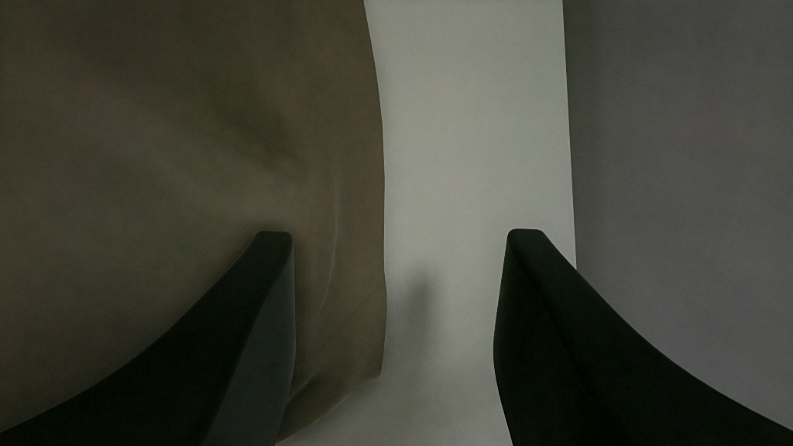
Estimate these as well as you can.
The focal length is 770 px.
Along the line the hand is pointing, how far ahead of the fingertips does point (622, 203) lie? Answer in centimeters.
The along-axis distance from the fingertips to point (622, 203) works out to 5 cm.

Determine the axial distance between the fingertips and point (632, 259). Answer in centimeters.
The along-axis distance from the fingertips to point (632, 259) works out to 5 cm.

How far is point (632, 259) laterally from where the fingertips are? Answer in centimeters.
The side offset from the fingertips to point (632, 259) works out to 6 cm to the right.

